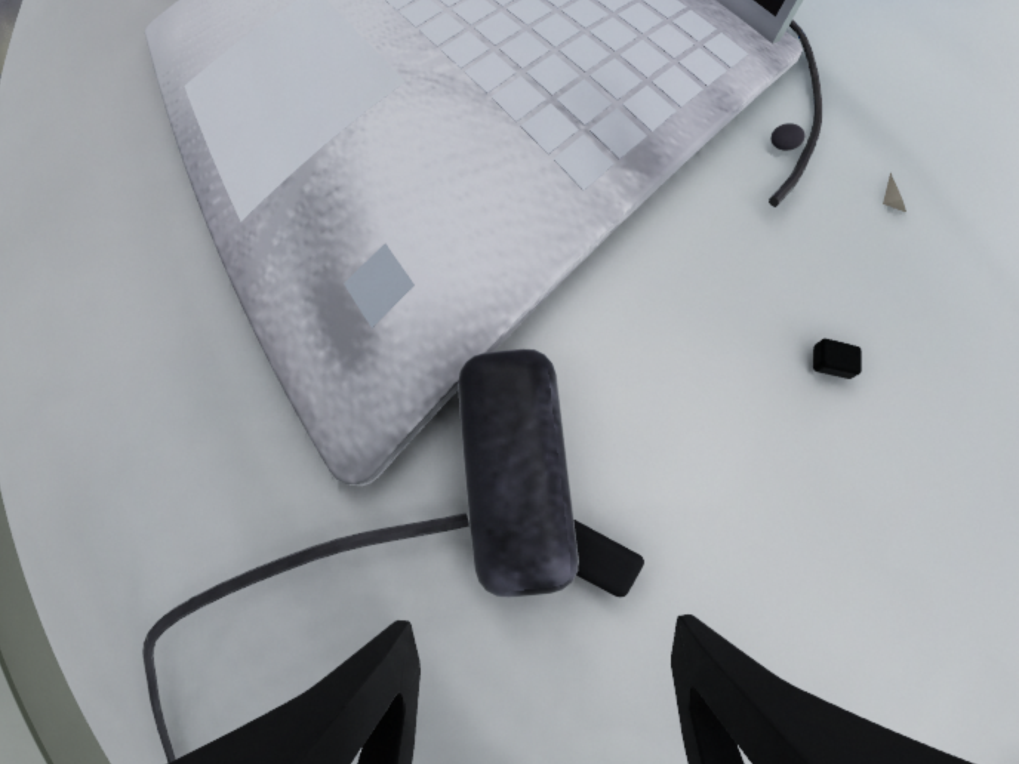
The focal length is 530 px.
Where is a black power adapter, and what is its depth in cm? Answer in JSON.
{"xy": [520, 535], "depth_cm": 13.8}
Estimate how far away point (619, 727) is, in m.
0.161
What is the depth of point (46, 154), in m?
0.209
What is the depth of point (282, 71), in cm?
20.8
